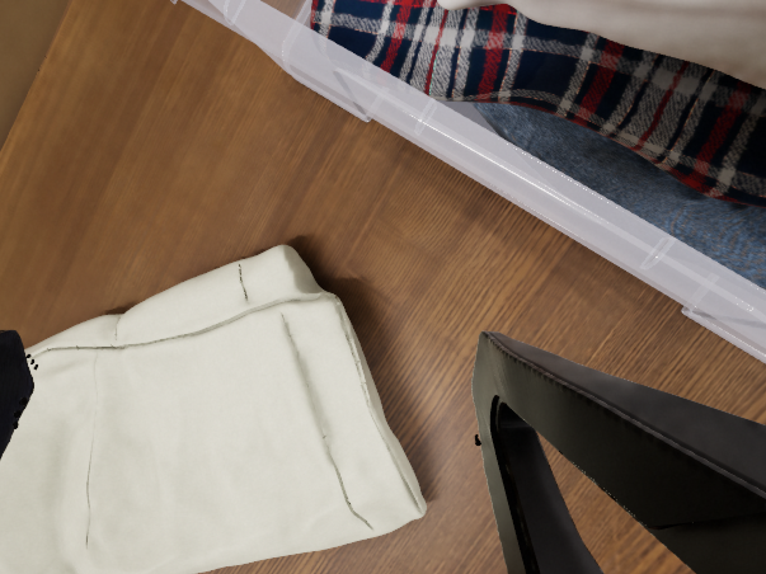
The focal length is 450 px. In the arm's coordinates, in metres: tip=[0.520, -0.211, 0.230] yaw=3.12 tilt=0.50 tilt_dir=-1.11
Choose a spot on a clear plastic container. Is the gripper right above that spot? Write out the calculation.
Clear plastic container: at (379, 98)
Where the gripper would land: (394, 307)
Error right in the image ≈ 0.015 m (measured parallel to the ground, though from here the point appears left of the landing spot)
Error up in the image ≈ 0.073 m
Image right, in the arm's axes = (cos(yaw), sin(yaw)) = (cos(3.12), sin(3.12)) = (-1.000, 0.022)
Image up, in the arm's axes = (-sin(yaw), cos(yaw)) = (-0.022, -1.000)
Move = error right × image right + error up × image up = 0.015 × (-1.000, 0.022) + 0.073 × (-0.022, -1.000) = (-0.017, -0.073) m
Goal = tip + move = (0.520, -0.211) + (-0.017, -0.073) = (0.503, -0.284) m
Distance to move = √((-0.017)² + (-0.073)²) = 0.075 m
Lined up (within 0.02 m)? 0.075 ≥ 0.02, so no
